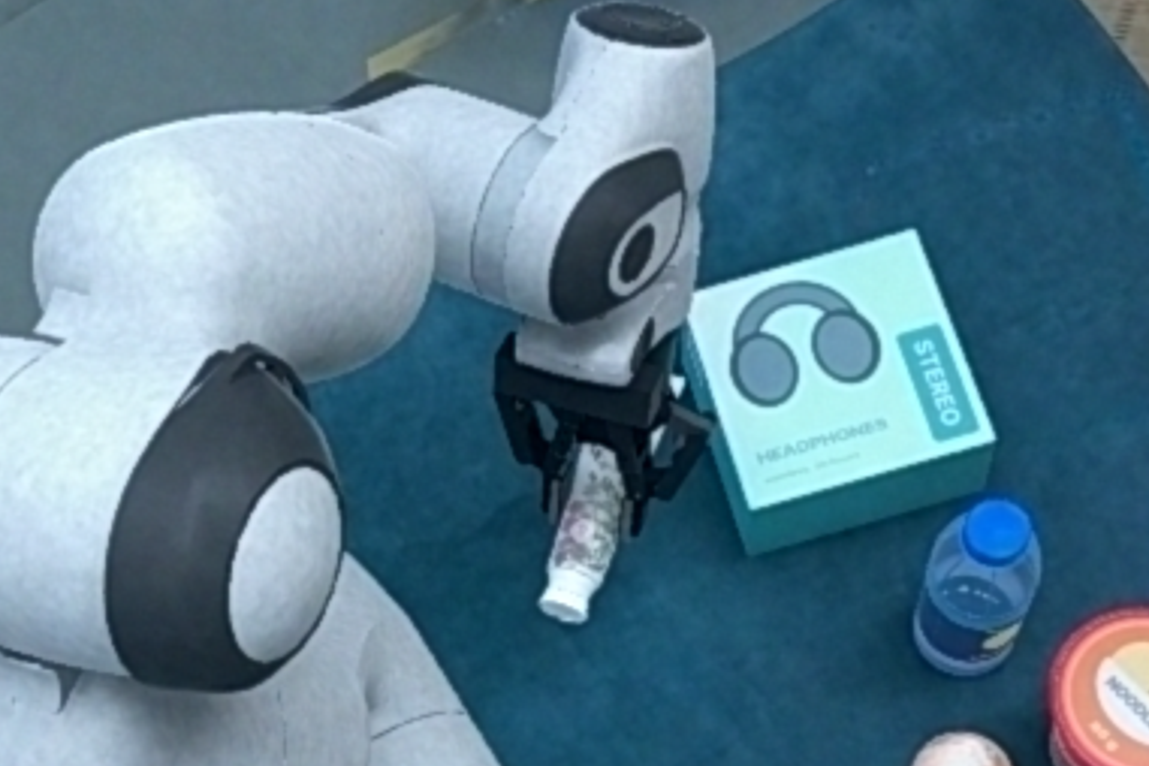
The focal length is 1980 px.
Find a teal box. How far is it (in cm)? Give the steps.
Location: (842, 426)
Edges: (799, 262), (873, 521)
Size in the image = √((873 − 799)² + (521 − 262)²) = 269 px
Real size ≈ 18.2 cm
Distance from the camera = focal length × real size / size in the image = 1980 × 18.2 / 269 = 134.0 cm
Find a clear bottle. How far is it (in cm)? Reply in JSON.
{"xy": [969, 634], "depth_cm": 122.6}
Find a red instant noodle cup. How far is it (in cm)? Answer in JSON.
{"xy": [1147, 737], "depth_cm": 114.7}
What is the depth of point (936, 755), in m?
1.235
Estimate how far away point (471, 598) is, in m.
1.385
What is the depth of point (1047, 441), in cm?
135.6
